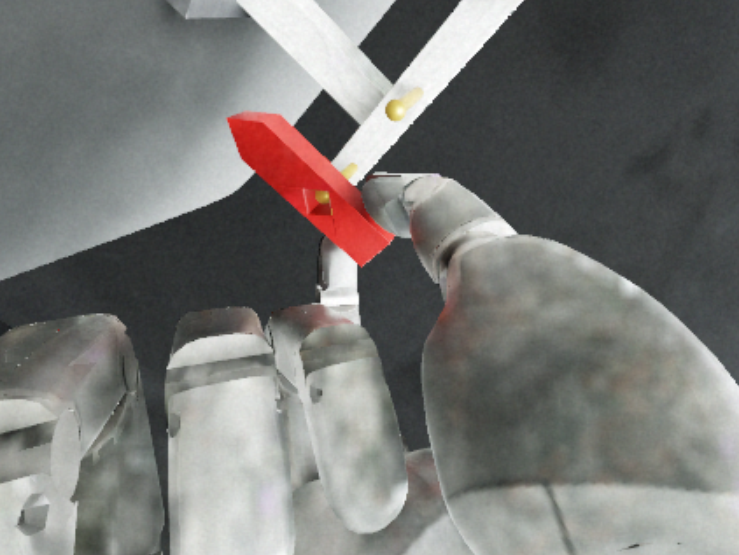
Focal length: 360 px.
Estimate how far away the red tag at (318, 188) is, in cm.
11.4
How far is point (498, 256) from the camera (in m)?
0.069
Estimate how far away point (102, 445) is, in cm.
6.0
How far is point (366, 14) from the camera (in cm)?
28.9
